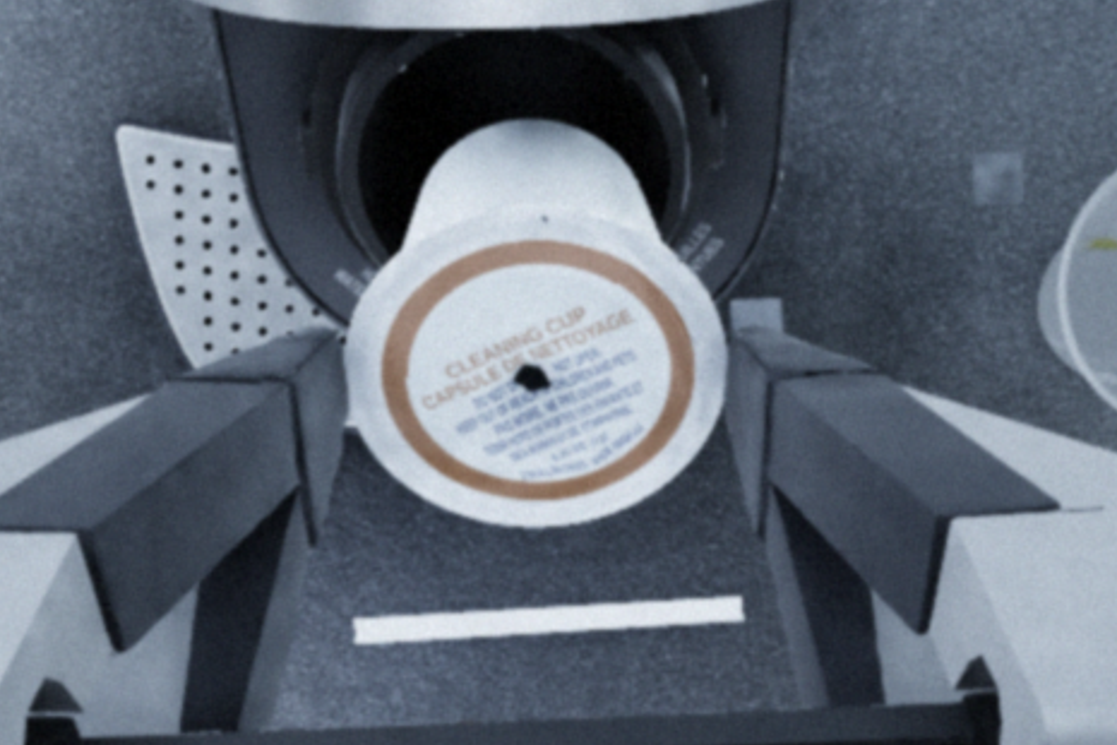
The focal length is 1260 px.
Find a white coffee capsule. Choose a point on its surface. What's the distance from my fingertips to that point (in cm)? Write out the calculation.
Where the fingertips would meet: at (537, 341), depth ≈ 16.8 cm
White coffee capsule: at (616, 364), depth ≈ 16.9 cm
Ahead = object depth - fingertip depth = 16.9 - 16.8 = 0.1 cm
Right of the fingertips ≈ 1.0 cm
Down from the fingertips ≈ 0.3 cm
Straight-line distance = √(ahead² + right² + down²) = √(0.1² + 1.0² + 0.3²) = 1.0 cm
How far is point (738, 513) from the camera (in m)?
0.489
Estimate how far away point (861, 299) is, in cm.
48.8
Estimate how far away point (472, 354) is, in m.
0.166
